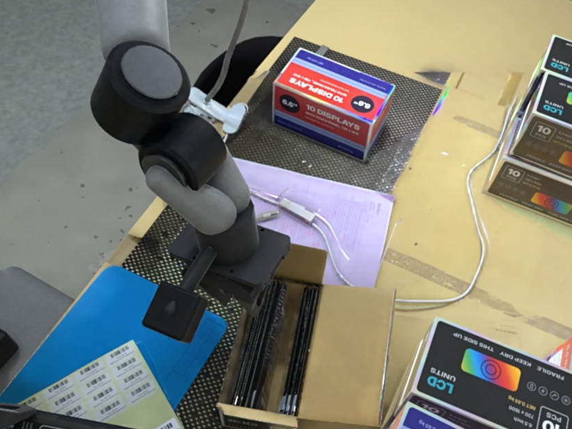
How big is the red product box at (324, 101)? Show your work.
Physical size ≈ 20.1 cm
Endpoints: (274, 81), (384, 125)
Size in pixels = √((384 − 274)² + (125 − 81)²) = 118 px
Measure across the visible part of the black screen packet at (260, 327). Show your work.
Physical size ≈ 16.5 cm
Endpoints: (240, 406), (273, 279)
Size in pixels = √((273 − 240)² + (406 − 279)²) = 131 px
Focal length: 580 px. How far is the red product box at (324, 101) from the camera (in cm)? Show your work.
Distance from the camera = focal length × physical size / size in pixels = 580 × 20.1 / 118 = 98.8 cm
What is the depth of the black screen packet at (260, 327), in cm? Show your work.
Distance from the camera = focal length × physical size / size in pixels = 580 × 16.5 / 131 = 73.1 cm
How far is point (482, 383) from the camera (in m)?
0.614
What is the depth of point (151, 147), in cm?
46.2
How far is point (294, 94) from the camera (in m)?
0.946
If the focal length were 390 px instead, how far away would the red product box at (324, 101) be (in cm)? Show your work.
Distance from the camera = focal length × physical size / size in pixels = 390 × 20.1 / 118 = 66.4 cm
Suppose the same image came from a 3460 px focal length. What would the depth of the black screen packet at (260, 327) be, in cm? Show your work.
Distance from the camera = focal length × physical size / size in pixels = 3460 × 16.5 / 131 = 435.8 cm
